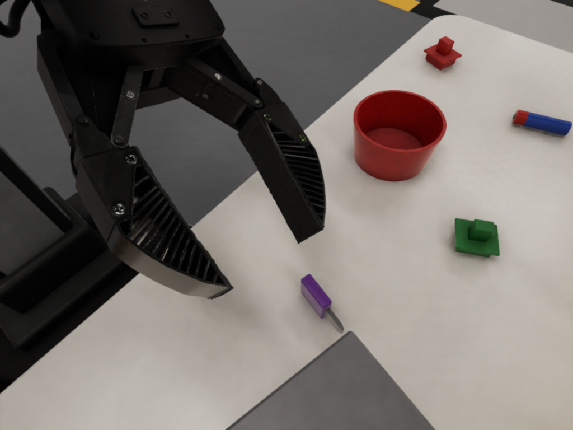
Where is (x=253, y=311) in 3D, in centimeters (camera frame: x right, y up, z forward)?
(-2.5, -7.2, 28.0)

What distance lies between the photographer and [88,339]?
0.272m

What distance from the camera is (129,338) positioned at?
272 millimetres

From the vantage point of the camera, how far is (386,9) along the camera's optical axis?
70.64 inches

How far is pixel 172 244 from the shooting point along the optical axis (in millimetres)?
178

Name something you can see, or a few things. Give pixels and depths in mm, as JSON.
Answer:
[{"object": "battery", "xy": [539, 123], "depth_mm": 367}, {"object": "red container", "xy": [386, 129], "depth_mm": 378}]

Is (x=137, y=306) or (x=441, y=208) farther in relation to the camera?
(x=441, y=208)

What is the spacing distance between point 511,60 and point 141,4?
1.423 feet

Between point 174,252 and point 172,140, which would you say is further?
point 172,140

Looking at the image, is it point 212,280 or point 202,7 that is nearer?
point 212,280

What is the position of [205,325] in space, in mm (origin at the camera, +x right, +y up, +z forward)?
(-60, -81, 275)

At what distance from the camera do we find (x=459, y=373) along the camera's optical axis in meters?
0.251

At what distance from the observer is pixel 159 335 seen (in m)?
0.272

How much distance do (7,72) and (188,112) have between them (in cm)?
87.1

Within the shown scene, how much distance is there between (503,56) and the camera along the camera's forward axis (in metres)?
0.447

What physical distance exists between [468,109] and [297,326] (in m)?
0.295

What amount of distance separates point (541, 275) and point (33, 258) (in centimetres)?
70.4

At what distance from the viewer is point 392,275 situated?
0.962 feet
